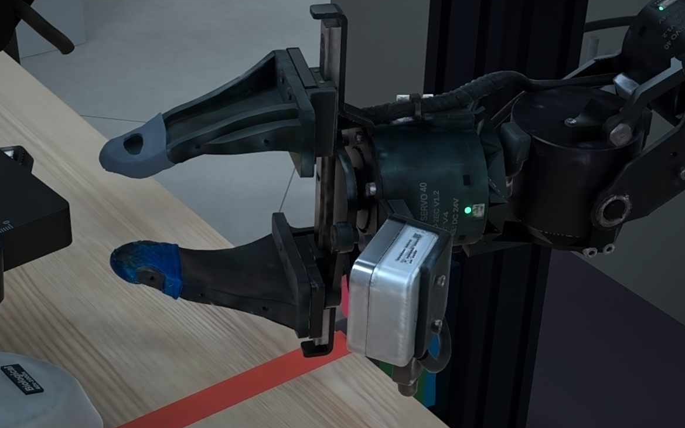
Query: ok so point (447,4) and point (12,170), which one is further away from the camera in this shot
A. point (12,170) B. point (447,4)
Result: B
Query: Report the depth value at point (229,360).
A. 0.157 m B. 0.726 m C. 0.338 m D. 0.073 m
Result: B
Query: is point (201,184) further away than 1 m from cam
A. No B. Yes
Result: B
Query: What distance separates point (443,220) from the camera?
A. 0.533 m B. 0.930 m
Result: A
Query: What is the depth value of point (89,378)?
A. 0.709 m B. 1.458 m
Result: A
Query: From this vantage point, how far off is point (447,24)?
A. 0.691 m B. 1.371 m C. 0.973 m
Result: A
